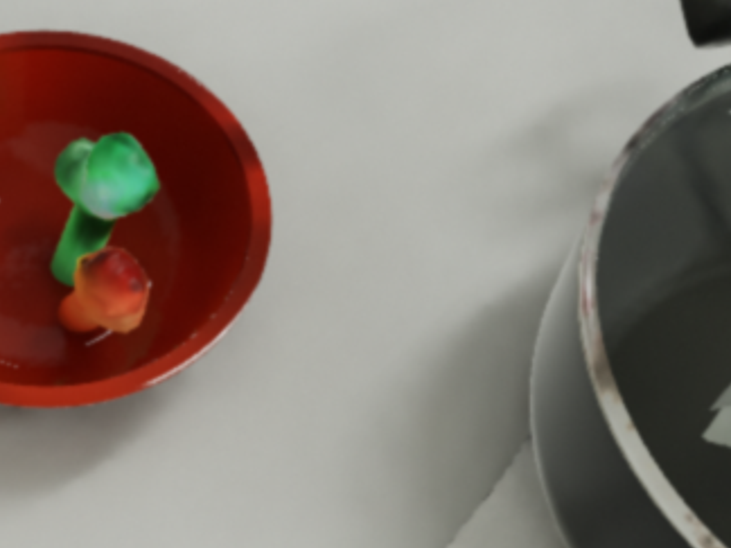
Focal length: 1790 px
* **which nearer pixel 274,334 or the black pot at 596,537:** The black pot at 596,537.
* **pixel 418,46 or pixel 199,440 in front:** Pixel 199,440.
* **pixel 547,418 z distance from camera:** 62.7 centimetres.
